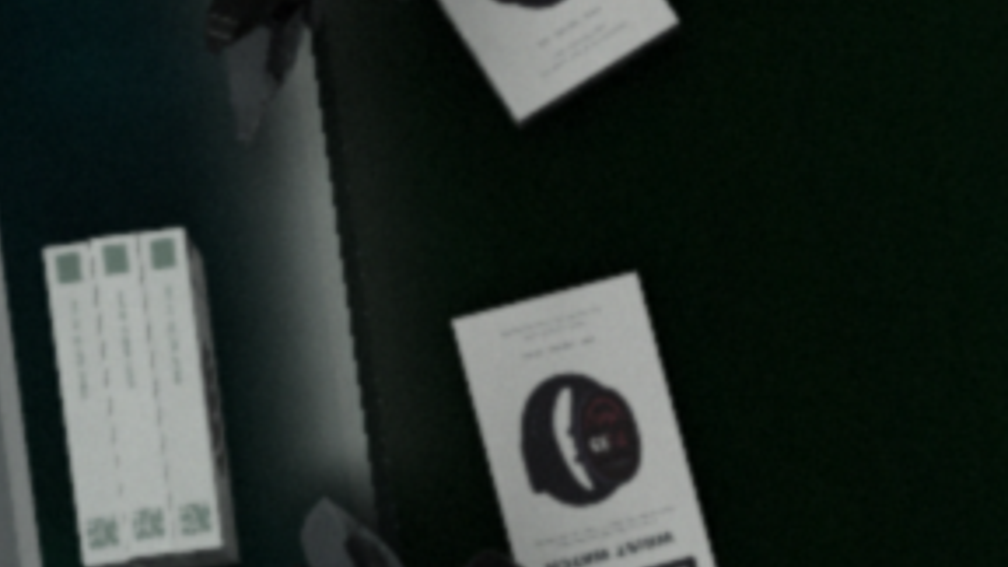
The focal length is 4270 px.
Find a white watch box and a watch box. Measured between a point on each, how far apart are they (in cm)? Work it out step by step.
White watch box: at (565, 477), depth ≈ 220.2 cm
Watch box: at (71, 344), depth ≈ 213.6 cm
Offset in the image plane ≈ 25.6 cm
Depth offset = 220.2 - 213.6 = 6.6 cm
Straight-line distance = √(offset in the image plane² + depth offset²) = √(25.6² + 6.6²) = 26.4 cm
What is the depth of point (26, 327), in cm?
223.8
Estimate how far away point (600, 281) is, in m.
2.211
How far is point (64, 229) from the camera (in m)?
2.242
